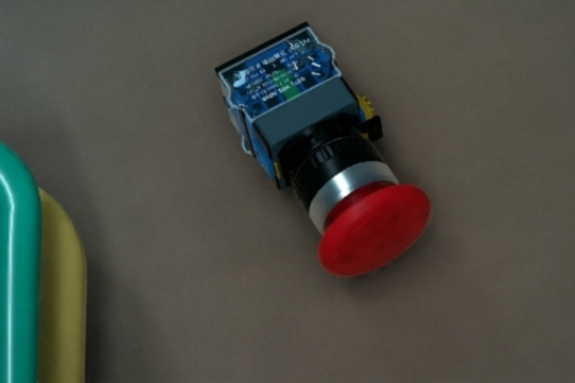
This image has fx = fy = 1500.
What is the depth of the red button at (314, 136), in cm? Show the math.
True size ~ 8.3 cm
Opposite edges: (254, 47), (396, 257)
Size in pixels = sqrt((396 - 254)**2 + (257 - 47)**2) = 254 px
Depth = focal length * true size / size in pixels = 1500 * 8.3 / 254 = 49.0 cm
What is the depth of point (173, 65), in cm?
52.2
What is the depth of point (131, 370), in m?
0.471
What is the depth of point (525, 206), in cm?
48.8
